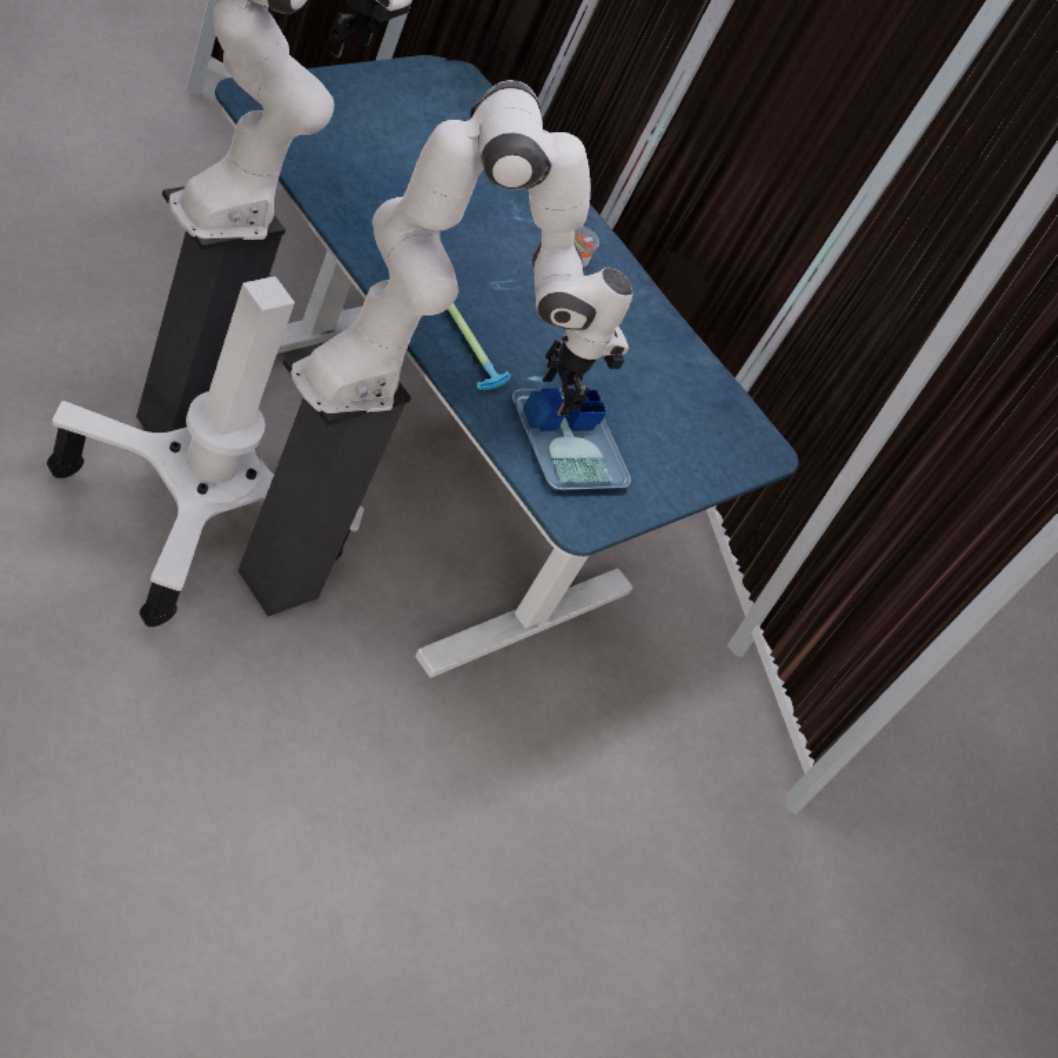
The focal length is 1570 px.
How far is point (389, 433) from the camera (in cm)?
325.9
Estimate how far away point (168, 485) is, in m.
3.49
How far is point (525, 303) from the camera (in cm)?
349.5
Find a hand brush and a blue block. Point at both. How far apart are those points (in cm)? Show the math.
Hand brush: at (565, 448), depth ≈ 323.5 cm
Blue block: at (537, 401), depth ≈ 321.3 cm
Offset across the image ≈ 11.1 cm
Depth offset = 323.5 - 321.3 = 2.2 cm
Distance = sqrt(offset across the image^2 + depth offset^2) = sqrt(11.1^2 + 2.2^2) = 11.3 cm
